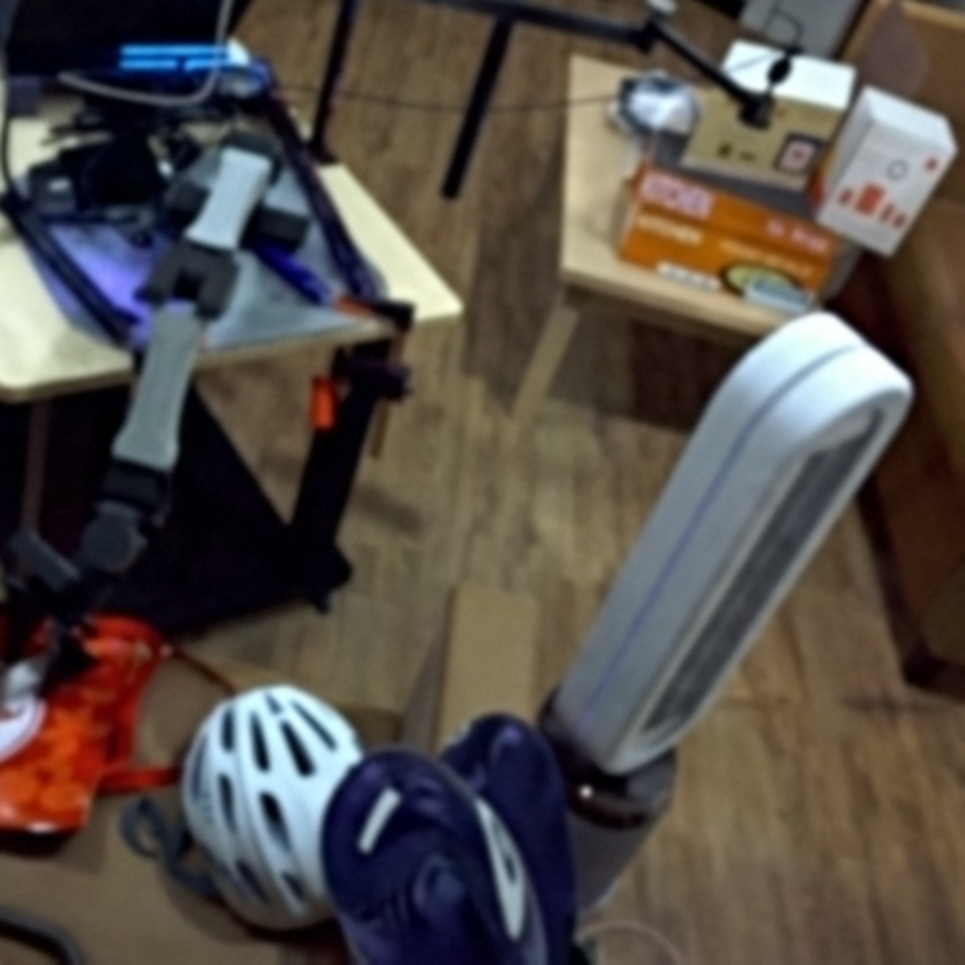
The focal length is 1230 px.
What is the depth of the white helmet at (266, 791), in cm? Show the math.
True size ≈ 22.5 cm
Endpoints: (214, 894), (314, 699)
Apparent size = √((314 − 214)² + (894 − 699)²) = 219 px
Depth = focal length × true size / apparent size = 1230 × 22.5 / 219 = 126.4 cm
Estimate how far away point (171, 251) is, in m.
1.44
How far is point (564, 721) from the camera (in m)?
1.69
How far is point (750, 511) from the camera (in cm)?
133.1
